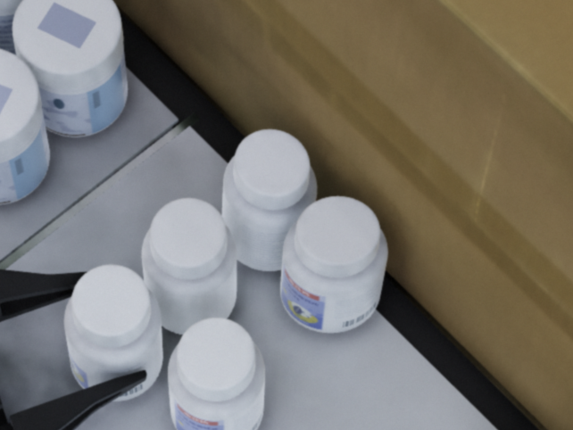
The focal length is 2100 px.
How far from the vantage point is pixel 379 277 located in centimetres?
109.9

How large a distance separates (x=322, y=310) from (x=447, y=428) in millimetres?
94

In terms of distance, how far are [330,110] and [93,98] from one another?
15.8cm

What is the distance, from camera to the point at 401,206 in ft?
3.509

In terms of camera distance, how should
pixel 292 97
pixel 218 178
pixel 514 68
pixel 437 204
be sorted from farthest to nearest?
pixel 218 178 > pixel 292 97 > pixel 437 204 > pixel 514 68

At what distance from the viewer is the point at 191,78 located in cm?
121.0

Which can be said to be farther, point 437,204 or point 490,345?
point 490,345

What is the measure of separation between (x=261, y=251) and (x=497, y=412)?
6.09 inches

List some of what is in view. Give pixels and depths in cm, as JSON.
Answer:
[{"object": "jar", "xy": [111, 100], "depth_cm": 116.5}]

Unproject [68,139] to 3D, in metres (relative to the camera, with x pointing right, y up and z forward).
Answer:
(-0.123, 0.043, 1.190)

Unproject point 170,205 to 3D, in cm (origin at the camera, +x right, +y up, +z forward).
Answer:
(-6.0, 0.5, 107.7)

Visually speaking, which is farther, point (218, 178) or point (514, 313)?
point (218, 178)

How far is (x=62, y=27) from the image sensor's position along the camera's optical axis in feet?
3.694

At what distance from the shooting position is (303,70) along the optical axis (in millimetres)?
1049

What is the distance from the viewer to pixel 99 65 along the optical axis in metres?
1.120

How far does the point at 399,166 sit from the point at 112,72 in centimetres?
19.3

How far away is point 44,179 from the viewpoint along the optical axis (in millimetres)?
1179

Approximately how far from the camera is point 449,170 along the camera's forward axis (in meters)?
0.981
